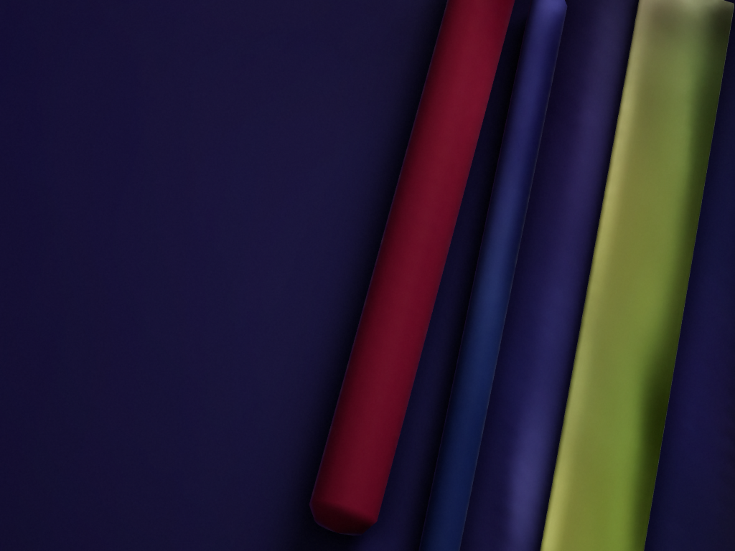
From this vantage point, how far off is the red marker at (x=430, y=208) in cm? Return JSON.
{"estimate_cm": 55.5}
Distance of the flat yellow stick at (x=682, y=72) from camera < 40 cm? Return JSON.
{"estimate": false}
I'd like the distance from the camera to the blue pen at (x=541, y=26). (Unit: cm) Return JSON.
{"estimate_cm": 57.6}
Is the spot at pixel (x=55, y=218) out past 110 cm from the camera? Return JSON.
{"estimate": false}
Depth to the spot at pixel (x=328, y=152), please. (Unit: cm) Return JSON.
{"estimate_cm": 57.5}
